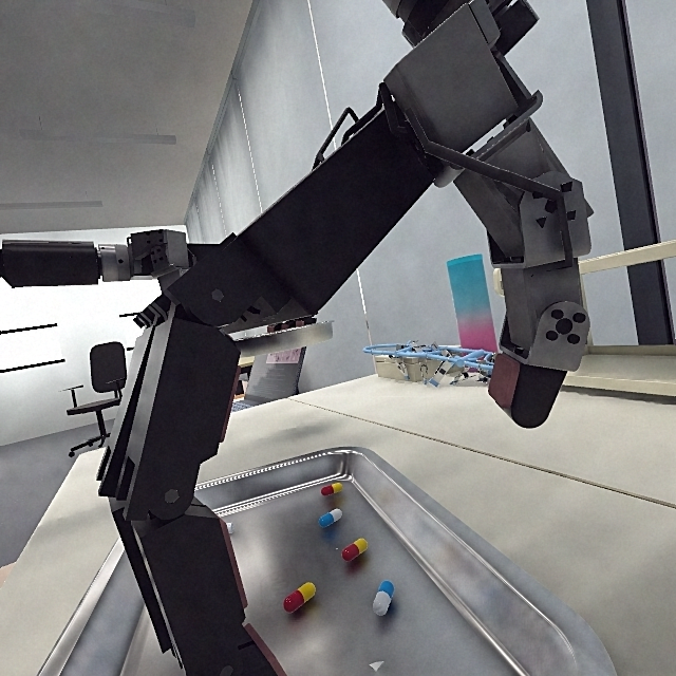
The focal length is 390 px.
The distance from the camera to the red yellow capsule seen at (293, 601) is 20.4 centimetres.
The actual distance between the red yellow capsule seen at (293, 601) and the blue white capsule seen at (386, 593) is close to 4.9 centimetres.
The difference in camera distance, the blue clothes hanger seen at (445, 365) minus the blue white capsule seen at (386, 593), is 49.4 centimetres.
